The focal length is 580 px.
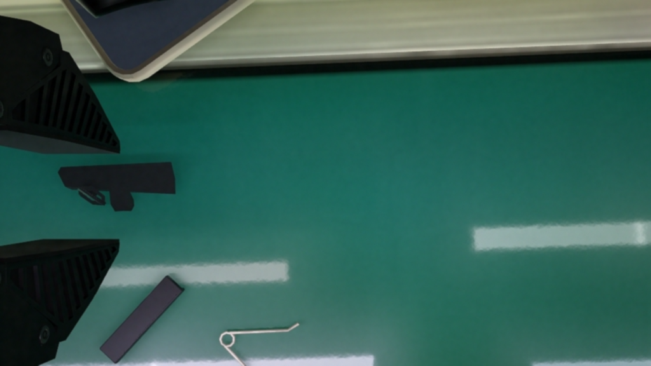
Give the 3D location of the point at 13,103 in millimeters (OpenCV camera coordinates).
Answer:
(-75, -19, 138)

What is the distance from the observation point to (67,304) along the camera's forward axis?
166 millimetres

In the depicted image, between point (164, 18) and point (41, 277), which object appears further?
point (164, 18)

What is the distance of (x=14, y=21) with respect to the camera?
13.9 centimetres

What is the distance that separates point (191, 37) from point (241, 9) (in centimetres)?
2.2

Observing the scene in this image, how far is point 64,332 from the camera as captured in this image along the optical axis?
162mm

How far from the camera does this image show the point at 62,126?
6.40 inches

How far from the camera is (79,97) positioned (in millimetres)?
172

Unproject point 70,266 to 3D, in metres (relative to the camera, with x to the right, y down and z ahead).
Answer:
(-0.074, 0.024, 0.167)

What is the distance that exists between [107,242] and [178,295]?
4.5 cm

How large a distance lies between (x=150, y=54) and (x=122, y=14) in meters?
0.02

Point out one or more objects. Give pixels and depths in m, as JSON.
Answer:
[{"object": "wire spring", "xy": [286, 330], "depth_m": 0.224}, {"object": "dark rectangular bar", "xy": [133, 325], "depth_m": 0.224}]

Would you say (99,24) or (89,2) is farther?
(99,24)

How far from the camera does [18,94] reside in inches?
5.52

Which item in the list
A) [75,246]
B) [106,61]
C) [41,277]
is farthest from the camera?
[106,61]

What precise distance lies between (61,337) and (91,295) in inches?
0.78

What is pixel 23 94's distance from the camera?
0.14 metres

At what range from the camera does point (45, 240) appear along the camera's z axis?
194mm
